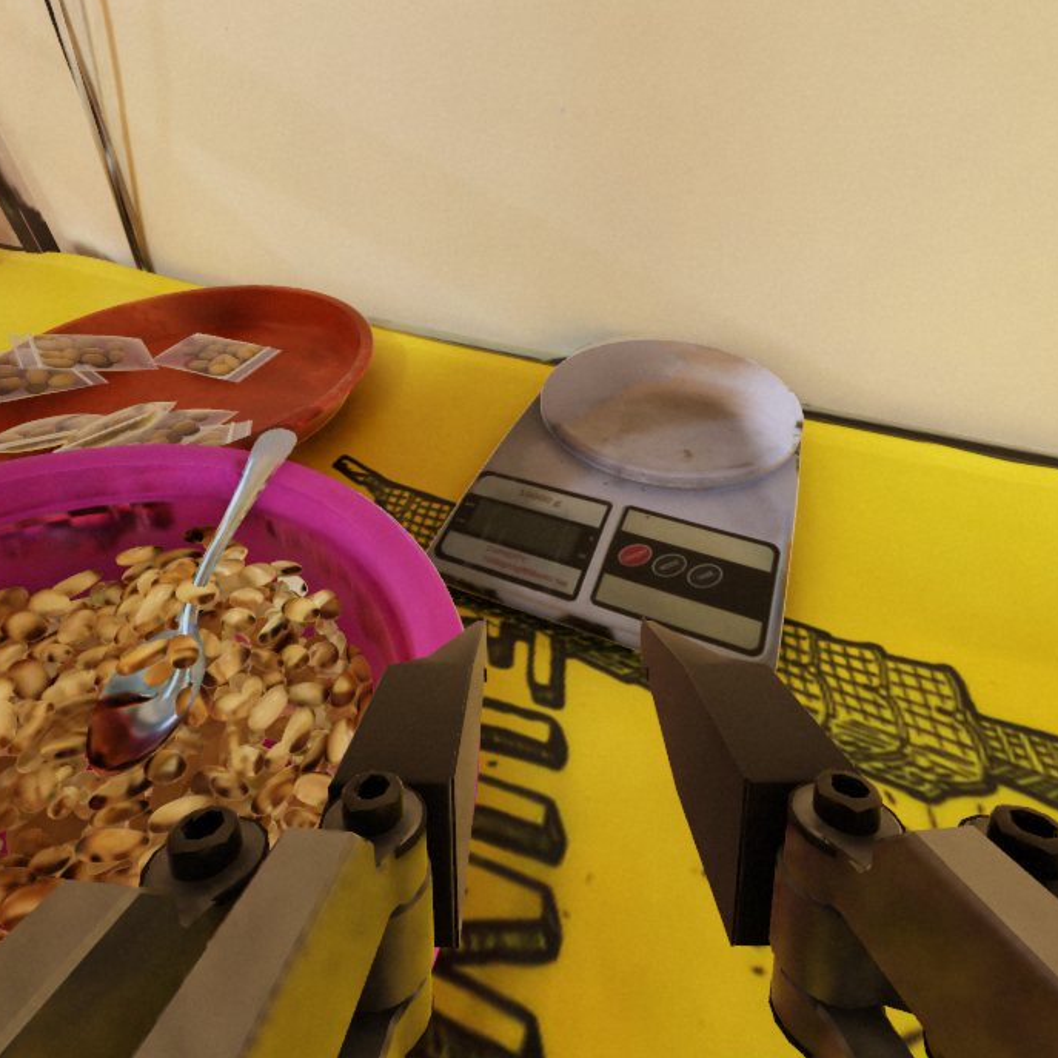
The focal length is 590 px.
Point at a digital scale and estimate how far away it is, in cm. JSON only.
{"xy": [633, 450], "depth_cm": 30.4}
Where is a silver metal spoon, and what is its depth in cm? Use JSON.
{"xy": [139, 715], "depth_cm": 17.9}
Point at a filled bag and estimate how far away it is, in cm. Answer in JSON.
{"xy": [117, 350], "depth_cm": 41.7}
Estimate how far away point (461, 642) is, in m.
0.098
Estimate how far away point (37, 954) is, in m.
0.033
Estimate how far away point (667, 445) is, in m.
0.306
